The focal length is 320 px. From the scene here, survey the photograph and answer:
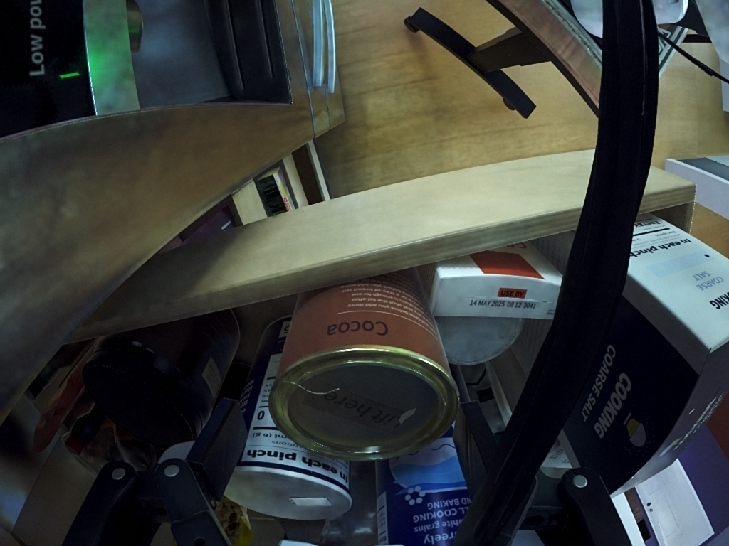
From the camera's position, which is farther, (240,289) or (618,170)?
(240,289)

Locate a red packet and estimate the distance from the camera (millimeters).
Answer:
(70, 397), 162 millimeters

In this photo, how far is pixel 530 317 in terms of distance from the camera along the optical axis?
0.140 m

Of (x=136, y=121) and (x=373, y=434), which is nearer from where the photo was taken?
(x=136, y=121)

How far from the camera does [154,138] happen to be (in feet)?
0.323

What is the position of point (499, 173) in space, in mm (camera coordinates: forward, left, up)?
(186, -87, 64)

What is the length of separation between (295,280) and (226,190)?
7.6cm

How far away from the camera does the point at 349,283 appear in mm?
139

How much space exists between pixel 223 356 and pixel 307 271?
129 mm

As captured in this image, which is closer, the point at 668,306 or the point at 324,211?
the point at 668,306

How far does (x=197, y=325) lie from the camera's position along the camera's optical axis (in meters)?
0.199

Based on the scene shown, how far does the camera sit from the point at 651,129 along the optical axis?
0.77 inches

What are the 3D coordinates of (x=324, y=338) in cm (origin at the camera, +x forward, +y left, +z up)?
(11.0, 1.4, -2.3)

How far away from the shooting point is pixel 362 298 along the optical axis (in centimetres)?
12.7

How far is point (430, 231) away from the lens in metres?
0.135

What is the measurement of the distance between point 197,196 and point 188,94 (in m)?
0.231

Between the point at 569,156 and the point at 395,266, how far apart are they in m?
0.174

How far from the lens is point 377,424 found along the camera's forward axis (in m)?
0.127
